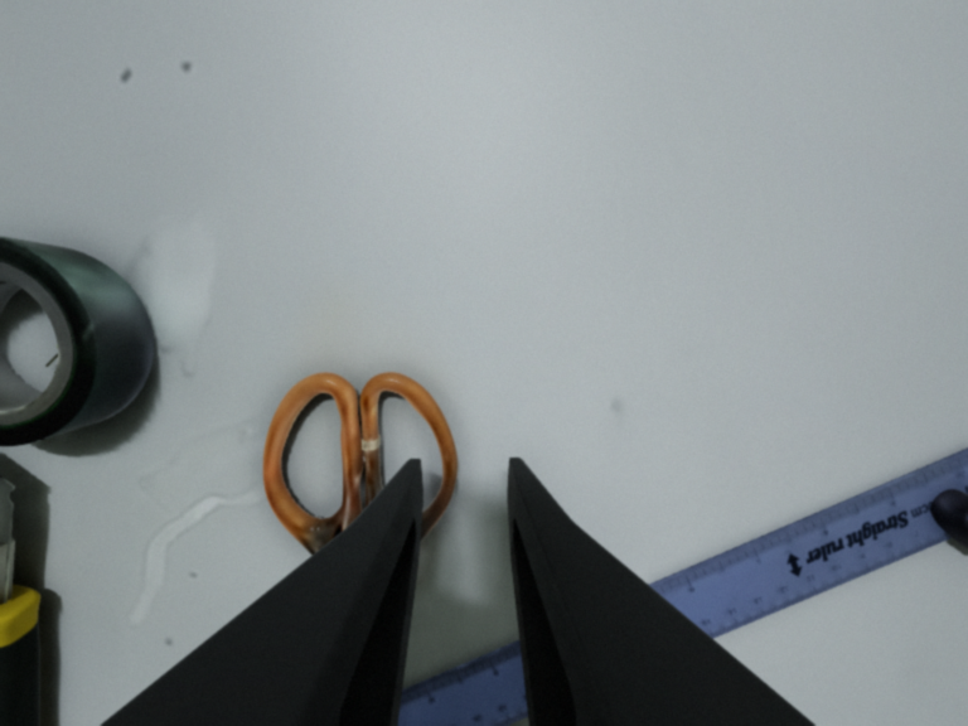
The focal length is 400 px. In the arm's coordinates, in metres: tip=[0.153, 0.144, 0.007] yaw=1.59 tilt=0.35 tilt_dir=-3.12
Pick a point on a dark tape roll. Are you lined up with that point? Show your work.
Dark tape roll: pixel (106, 342)
Where the gripper would land: (466, 439)
Offset right in the image ≈ -0.099 m
Offset up in the image ≈ 0.034 m
Image right, in the arm's axes = (cos(yaw), sin(yaw)) = (cos(1.59), sin(1.59)) = (-0.019, 1.000)
Image up, in the arm's axes = (-sin(yaw), cos(yaw)) = (-1.000, -0.019)
Move = offset right × image right + offset up × image up = -0.099 × (-0.019, 1.000) + 0.034 × (-1.000, -0.019) = (-0.032, -0.100) m
New position = tip + move = (0.153, 0.144) + (-0.032, -0.100) = (0.121, 0.044) m
Length of the move = √((-0.032)² + (-0.100)²) = 0.105 m
Lined up (within 0.02 m)? 0.105 ≥ 0.02, so no
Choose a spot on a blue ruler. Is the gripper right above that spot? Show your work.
Blue ruler: pixel (870, 523)
Where the gripper would land: (466, 439)
Offset right in the image ≈ 0.144 m
Offset up in the image ≈ -0.032 m
Image right, in the arm's axes = (cos(yaw), sin(yaw)) = (cos(1.59), sin(1.59)) = (-0.019, 1.000)
Image up, in the arm's axes = (-sin(yaw), cos(yaw)) = (-1.000, -0.019)
Move = offset right × image right + offset up × image up = 0.144 × (-0.019, 1.000) + (-0.032) × (-1.000, -0.019) = (0.029, 0.145) m
New position = tip + move = (0.153, 0.144) + (0.029, 0.145) = (0.182, 0.289) m
Length of the move = √(0.029² + 0.145²) = 0.148 m
Lined up (within 0.02 m)? 0.148 ≥ 0.02, so no
